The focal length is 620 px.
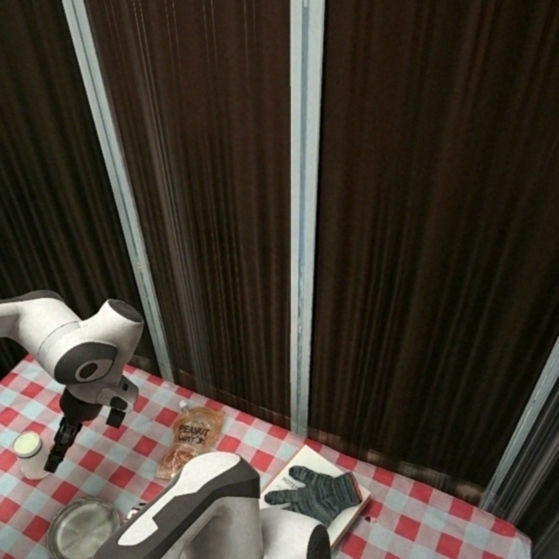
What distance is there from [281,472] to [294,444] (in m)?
0.097

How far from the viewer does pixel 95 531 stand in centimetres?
119.7

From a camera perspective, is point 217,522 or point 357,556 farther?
point 357,556

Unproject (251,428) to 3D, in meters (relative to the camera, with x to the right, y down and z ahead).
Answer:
(-0.062, 0.327, 1.357)

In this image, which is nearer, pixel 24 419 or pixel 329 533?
pixel 329 533

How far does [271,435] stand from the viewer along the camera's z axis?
1344 mm

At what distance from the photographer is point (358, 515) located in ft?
3.985

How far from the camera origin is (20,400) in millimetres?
1417

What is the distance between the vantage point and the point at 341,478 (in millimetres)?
1224

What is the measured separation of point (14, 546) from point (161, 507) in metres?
0.760

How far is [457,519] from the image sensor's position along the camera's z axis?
120.7 centimetres

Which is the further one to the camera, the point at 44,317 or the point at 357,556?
the point at 357,556

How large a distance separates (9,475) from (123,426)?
246 mm

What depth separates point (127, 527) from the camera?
56.7cm

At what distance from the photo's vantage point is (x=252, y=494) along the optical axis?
678 mm

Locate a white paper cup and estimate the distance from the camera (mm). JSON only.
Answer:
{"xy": [35, 454], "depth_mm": 1236}

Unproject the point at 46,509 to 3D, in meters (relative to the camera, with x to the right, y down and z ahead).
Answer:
(-0.465, 0.459, 1.232)

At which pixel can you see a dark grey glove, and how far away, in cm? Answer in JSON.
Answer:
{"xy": [325, 505], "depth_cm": 118.4}

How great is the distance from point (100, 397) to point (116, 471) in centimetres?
28.7
